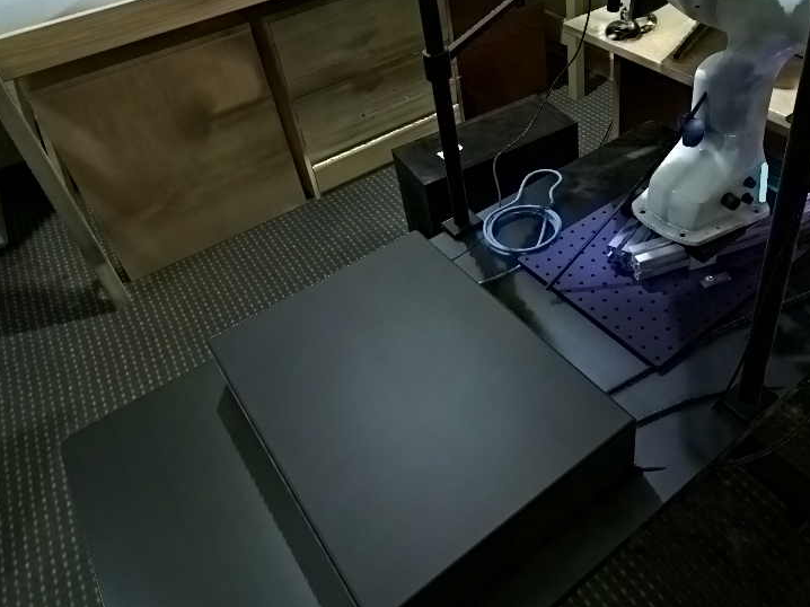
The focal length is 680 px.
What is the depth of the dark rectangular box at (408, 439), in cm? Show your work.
Real span ≈ 35.5 cm
Endpoints: (296, 504), (560, 353)
Apparent span = √((560 - 296)² + (504 - 353)²) = 304 px
Depth = focal length · real span / apparent span = 680 · 35.5 / 304 = 79.4 cm
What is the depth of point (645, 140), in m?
1.40
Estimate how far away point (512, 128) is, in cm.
201.2
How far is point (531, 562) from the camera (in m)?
0.76
